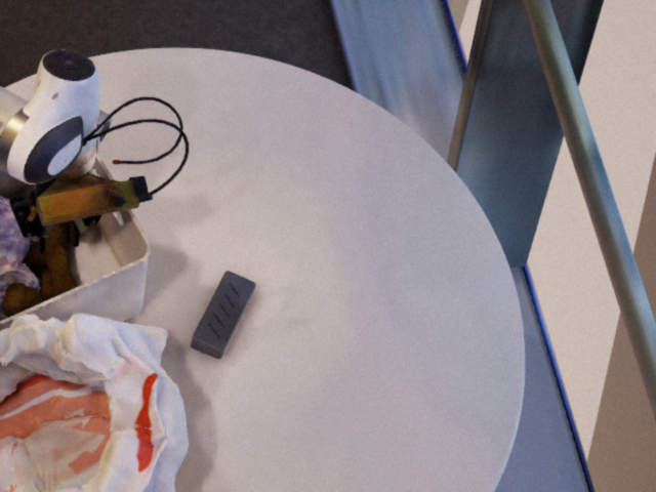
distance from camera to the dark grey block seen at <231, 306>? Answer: 3.18 m
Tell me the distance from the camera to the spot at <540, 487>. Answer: 3.90 m
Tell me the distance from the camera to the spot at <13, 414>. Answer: 3.08 m
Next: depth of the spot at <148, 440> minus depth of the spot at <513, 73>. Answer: -0.62 m
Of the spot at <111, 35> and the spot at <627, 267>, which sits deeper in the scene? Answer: the spot at <111, 35>
